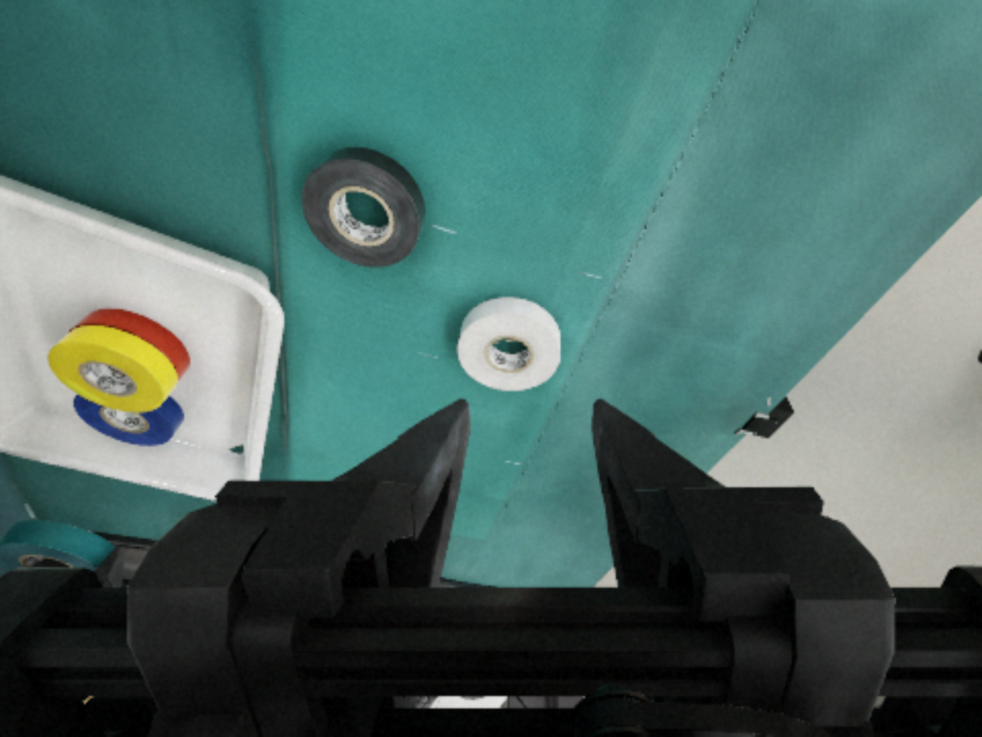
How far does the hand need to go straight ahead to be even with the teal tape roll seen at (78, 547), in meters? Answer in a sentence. Measured along the approach axis, the fingertips are short of the teal tape roll seen at (78, 547) by 0.144 m.
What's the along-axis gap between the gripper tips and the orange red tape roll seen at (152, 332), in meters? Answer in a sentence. The axial distance from the jaws to the orange red tape roll seen at (152, 332) is 0.218 m.
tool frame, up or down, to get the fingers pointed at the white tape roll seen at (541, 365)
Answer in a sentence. For pointing at the white tape roll seen at (541, 365), the required vertical shift in the end effector's frame is down.
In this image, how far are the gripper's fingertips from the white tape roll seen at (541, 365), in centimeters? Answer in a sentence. Measured from the fingertips, the white tape roll seen at (541, 365) is 21.8 cm away.
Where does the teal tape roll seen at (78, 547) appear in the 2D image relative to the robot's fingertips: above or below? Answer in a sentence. In the 2D image, the teal tape roll seen at (78, 547) is below the robot's fingertips.
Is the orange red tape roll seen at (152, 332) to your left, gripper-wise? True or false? true
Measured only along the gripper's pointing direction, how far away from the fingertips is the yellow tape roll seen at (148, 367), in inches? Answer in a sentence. Along where the gripper points, the separation between its tips and the yellow tape roll seen at (148, 367) is 7.8 in.
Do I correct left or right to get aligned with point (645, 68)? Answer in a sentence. Relative to my fingers, point (645, 68) is on my right.
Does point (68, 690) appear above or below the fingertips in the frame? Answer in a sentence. Point (68, 690) appears below the fingertips in the frame.
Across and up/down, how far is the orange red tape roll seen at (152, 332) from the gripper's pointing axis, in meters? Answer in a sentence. The sideways and vertical offset from the gripper's axis to the orange red tape roll seen at (152, 332) is 0.296 m to the left and 0.056 m down.
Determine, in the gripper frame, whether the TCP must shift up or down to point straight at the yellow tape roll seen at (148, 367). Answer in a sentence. In gripper coordinates, the vertical direction toward the yellow tape roll seen at (148, 367) is down.
